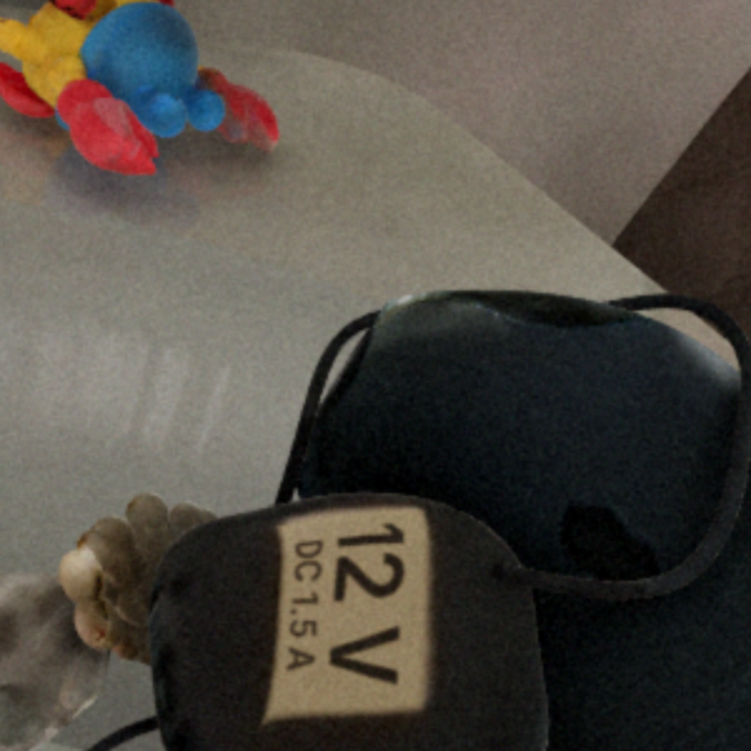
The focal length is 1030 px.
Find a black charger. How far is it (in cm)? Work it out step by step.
Position in the image: (381, 612)
Opposite edges: (155, 707), (540, 659)
Apparent size = √((540 - 155)² + (707 - 659)²) = 388 px
True size ≈ 8.2 cm
Depth = focal length × true size / apparent size = 1030 × 8.2 / 388 = 21.8 cm
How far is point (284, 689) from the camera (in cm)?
21.3
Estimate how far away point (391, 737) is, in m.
0.207
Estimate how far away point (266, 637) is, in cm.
22.0
